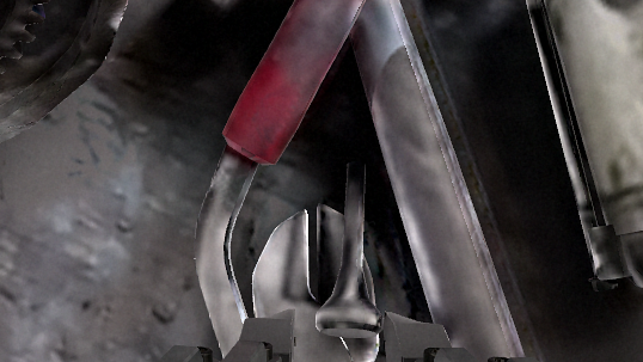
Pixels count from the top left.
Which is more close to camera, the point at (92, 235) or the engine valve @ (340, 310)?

engine valve @ (340, 310)

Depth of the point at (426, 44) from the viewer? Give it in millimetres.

284

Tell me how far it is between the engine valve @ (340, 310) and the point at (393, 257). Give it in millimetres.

43

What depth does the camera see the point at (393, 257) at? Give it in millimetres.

272

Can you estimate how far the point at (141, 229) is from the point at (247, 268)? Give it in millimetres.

40

